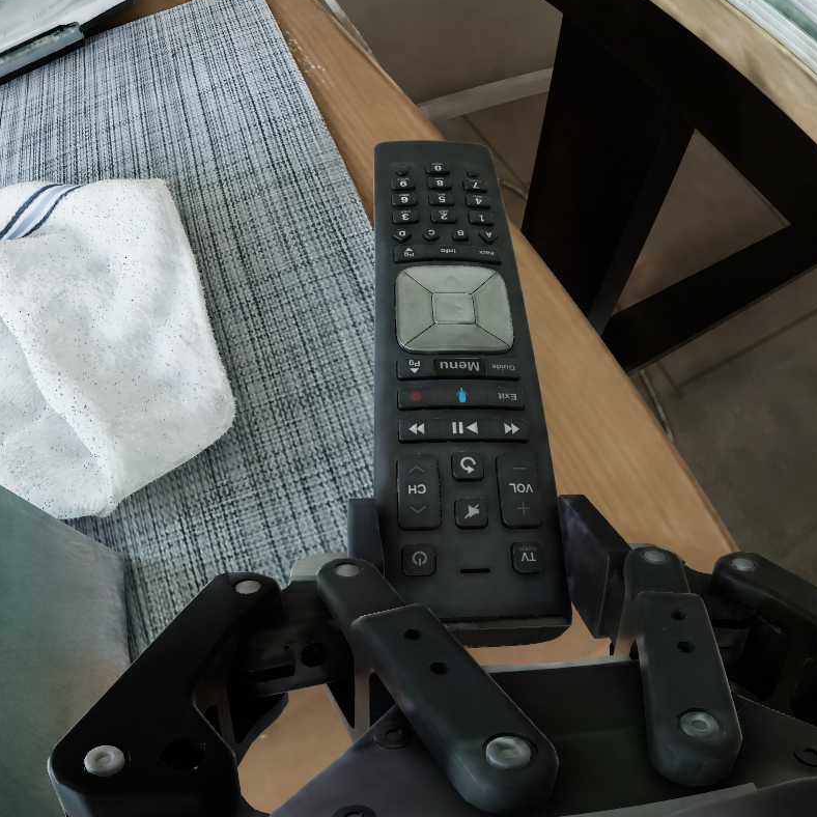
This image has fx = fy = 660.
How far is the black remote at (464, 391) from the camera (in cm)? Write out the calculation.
Actual size ≈ 4.7 cm
Edge pixels: (374, 403), (538, 382)
Size in the image = √((538 − 374)² + (403 − 382)²) = 165 px
Distance = focal length × actual size ÷ size in the image = 660 × 4.7 ÷ 165 = 18.8 cm
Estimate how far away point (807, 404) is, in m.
0.94
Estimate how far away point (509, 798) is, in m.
0.07
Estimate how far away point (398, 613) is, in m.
0.10
